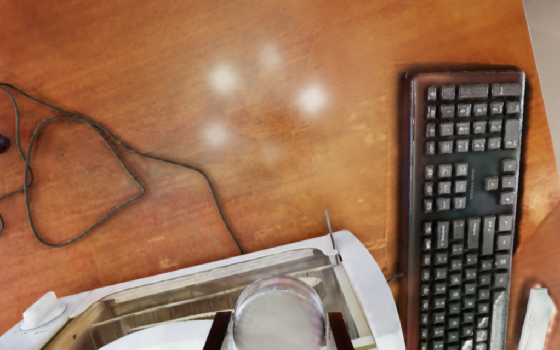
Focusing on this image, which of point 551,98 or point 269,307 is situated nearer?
point 269,307

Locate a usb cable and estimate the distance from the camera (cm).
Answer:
(79, 118), 36.5 cm

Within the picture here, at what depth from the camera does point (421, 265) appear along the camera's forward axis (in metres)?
0.387

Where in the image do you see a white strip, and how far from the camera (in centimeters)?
(535, 303), 41.5 centimeters

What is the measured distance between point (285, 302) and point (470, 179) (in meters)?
0.318

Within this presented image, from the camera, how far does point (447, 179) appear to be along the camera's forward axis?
37.2 centimetres

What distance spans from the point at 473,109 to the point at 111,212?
421 mm

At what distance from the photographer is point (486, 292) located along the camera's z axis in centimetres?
39.9

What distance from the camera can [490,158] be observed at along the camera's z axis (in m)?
0.374

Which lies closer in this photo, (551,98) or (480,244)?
(480,244)

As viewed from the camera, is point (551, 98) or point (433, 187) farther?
point (551, 98)

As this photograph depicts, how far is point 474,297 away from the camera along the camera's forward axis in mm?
399

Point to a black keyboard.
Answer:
(463, 211)

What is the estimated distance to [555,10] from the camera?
43.26 inches

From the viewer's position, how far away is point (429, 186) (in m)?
0.365

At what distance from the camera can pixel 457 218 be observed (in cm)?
37.8

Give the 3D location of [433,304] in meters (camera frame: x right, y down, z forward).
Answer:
(0.183, 0.155, 0.395)

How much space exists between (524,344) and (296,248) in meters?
0.333

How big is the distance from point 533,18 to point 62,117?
4.562 ft

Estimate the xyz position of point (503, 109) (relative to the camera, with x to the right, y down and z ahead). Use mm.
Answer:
(246, -72, 363)
